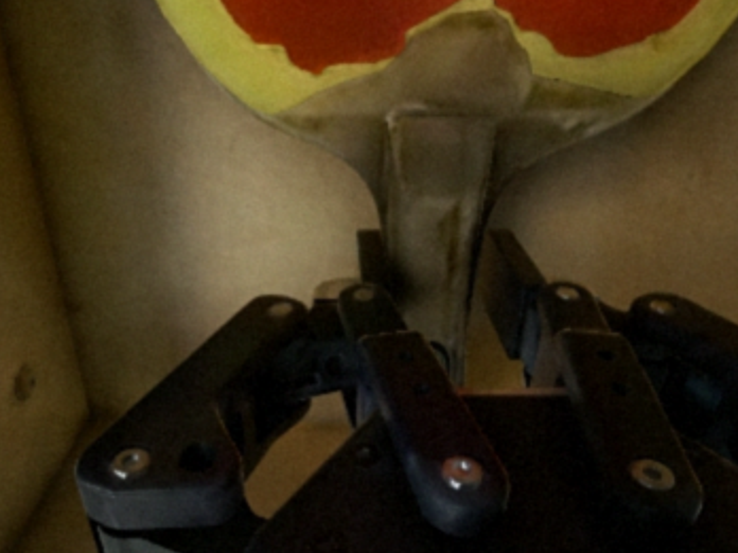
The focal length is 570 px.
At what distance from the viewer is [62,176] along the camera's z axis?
0.180m

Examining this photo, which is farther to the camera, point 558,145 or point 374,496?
point 558,145

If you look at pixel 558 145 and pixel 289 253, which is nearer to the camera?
pixel 558 145

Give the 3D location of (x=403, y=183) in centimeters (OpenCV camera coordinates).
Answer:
(0.8, -2.3, 14.4)

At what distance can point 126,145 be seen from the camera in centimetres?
17.6

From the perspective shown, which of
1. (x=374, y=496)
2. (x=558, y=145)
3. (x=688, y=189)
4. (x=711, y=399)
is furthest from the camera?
(x=688, y=189)

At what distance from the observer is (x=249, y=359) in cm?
10.5

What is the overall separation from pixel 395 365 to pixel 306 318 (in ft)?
0.097

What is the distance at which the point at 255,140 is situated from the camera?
0.177 m

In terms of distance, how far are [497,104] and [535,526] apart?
102mm

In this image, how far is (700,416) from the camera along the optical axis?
0.418ft

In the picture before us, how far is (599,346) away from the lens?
10.4 cm

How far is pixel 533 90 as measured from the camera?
0.144 meters

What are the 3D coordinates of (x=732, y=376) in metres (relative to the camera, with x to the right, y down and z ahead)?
(0.068, 0.019, 0.112)

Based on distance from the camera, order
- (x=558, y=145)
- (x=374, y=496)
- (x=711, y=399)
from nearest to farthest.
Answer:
(x=374, y=496), (x=711, y=399), (x=558, y=145)

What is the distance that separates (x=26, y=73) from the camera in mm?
165

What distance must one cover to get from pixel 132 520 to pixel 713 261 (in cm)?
19.8

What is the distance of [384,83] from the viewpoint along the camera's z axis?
0.461ft

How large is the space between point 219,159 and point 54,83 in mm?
52

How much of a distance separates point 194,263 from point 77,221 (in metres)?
0.040

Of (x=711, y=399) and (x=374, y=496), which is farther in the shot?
(x=711, y=399)

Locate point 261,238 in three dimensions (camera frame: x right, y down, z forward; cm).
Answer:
(-3.7, -1.3, 19.2)

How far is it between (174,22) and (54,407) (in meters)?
0.140
